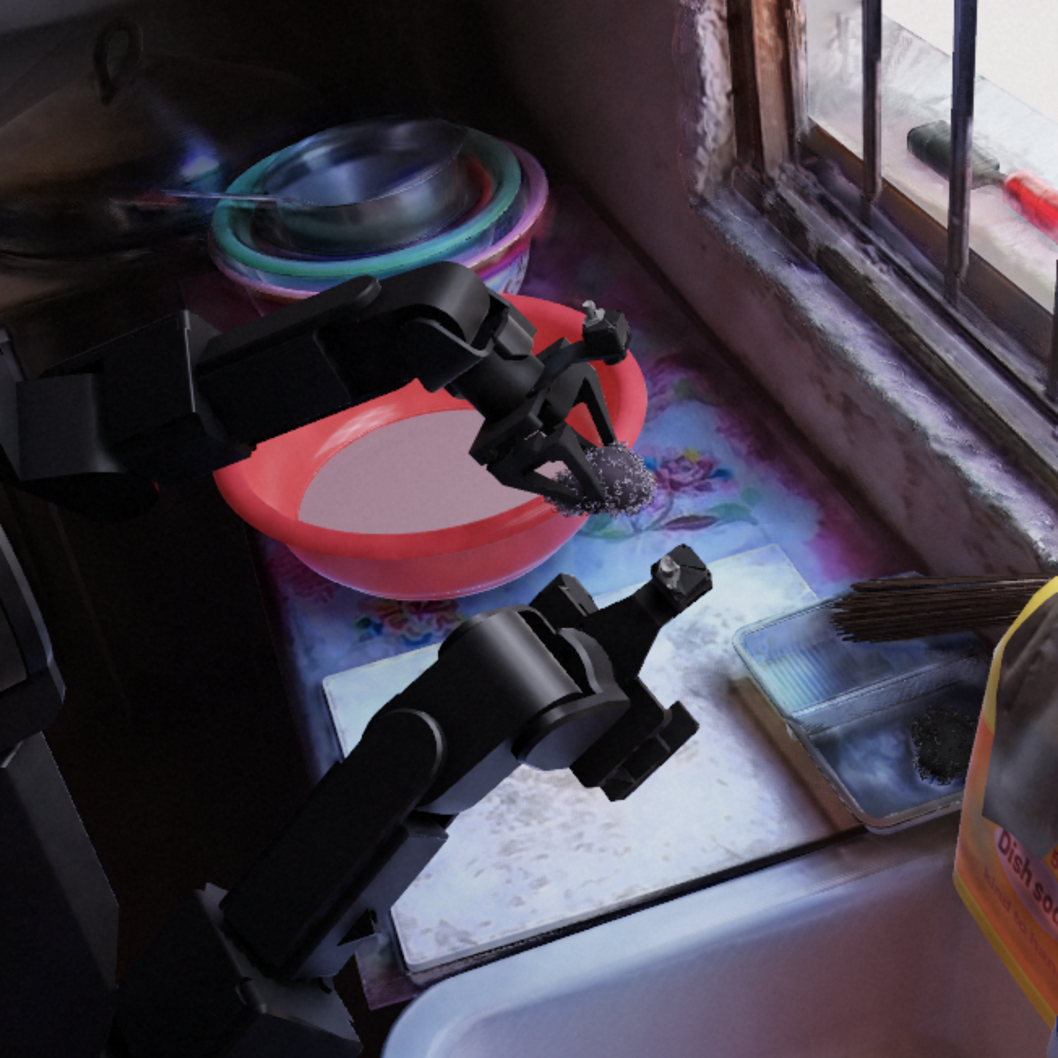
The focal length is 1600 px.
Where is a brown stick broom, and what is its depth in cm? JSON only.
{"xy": [922, 599], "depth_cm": 111.1}
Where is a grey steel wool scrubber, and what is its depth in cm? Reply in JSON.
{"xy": [635, 487], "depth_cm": 114.8}
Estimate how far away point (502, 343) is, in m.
1.11
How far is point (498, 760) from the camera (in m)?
0.83
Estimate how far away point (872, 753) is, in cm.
112.3
